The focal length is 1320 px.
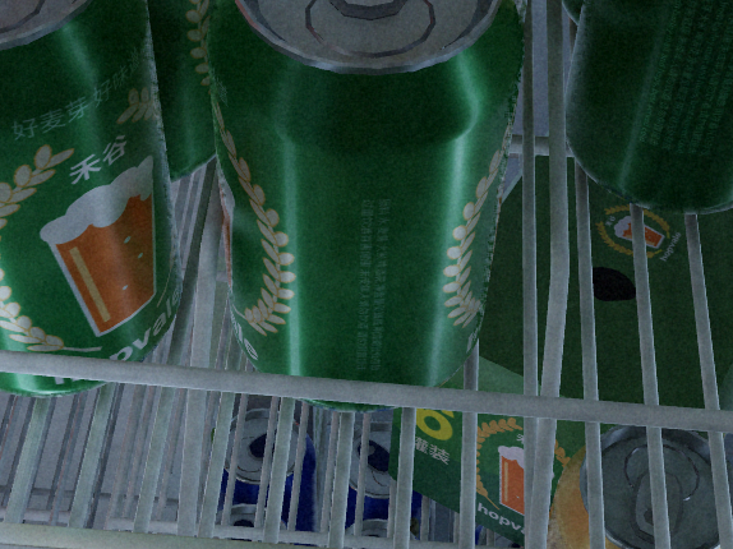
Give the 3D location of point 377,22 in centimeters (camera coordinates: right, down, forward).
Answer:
(0.2, -4.9, 25.8)

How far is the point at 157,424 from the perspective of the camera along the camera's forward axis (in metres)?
0.33

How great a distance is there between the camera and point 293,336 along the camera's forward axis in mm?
306

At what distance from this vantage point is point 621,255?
568mm

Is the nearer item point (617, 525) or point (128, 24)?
point (128, 24)

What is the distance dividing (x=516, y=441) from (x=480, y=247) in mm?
268

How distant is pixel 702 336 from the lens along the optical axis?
13.87 inches

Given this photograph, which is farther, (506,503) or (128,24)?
(506,503)

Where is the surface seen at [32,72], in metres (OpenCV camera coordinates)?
(-0.064, -0.039, 0.252)

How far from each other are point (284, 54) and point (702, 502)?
25.9 centimetres

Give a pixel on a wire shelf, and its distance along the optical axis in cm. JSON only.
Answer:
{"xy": [530, 344], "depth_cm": 34.9}

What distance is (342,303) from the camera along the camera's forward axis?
0.29 meters

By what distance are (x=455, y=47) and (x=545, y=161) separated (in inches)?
14.16

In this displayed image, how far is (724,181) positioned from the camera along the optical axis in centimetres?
36.0

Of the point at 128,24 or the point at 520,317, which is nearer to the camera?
the point at 128,24

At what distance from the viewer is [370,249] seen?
0.906 feet

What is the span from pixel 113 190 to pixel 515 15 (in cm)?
9.3

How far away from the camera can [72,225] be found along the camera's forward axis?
0.924 feet
